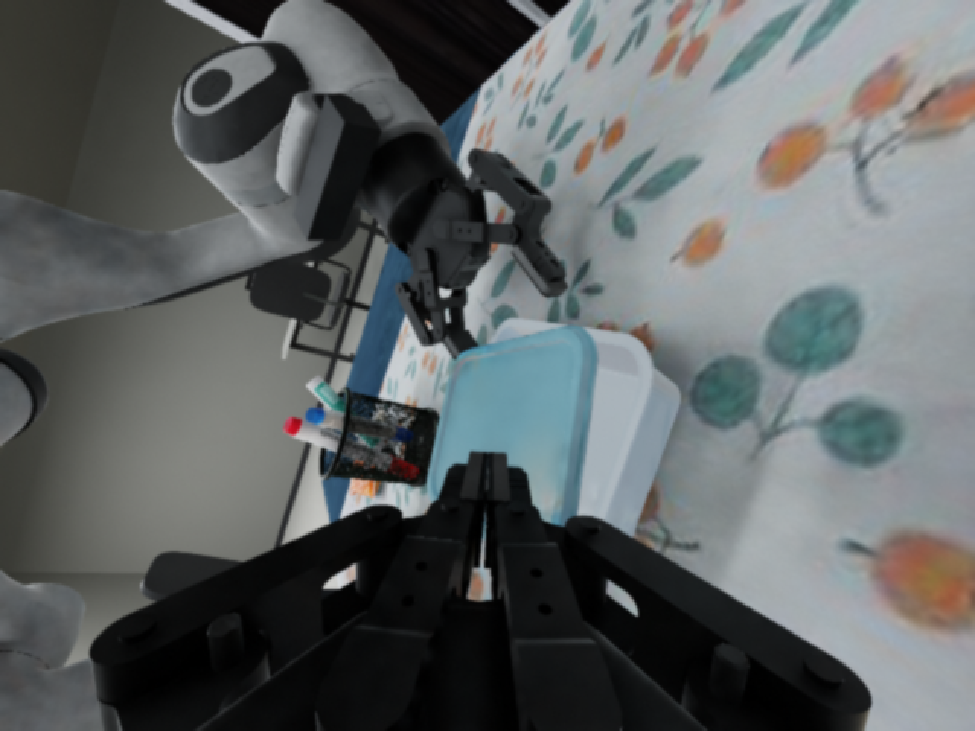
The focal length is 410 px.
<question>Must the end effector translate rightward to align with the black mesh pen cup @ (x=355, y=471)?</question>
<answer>nope</answer>
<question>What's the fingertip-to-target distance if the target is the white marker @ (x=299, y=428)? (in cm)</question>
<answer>around 24.5cm</answer>
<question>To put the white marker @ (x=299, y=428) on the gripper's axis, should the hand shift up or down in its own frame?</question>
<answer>down</answer>
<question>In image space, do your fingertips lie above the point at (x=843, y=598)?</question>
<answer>yep</answer>
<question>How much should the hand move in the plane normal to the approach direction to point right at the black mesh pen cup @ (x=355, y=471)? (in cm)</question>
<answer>left: 12.9cm, down: 10.0cm</answer>
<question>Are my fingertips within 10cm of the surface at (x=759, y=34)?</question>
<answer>nope</answer>
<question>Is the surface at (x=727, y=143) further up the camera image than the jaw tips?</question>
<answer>yep</answer>
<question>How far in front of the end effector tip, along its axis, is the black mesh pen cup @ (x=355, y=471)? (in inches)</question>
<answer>around 8.5in</answer>
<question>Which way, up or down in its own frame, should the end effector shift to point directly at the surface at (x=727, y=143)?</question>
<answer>up</answer>
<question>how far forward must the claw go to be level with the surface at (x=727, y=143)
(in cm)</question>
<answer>around 9.4cm</answer>
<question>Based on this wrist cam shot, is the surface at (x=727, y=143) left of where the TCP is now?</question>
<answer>nope</answer>
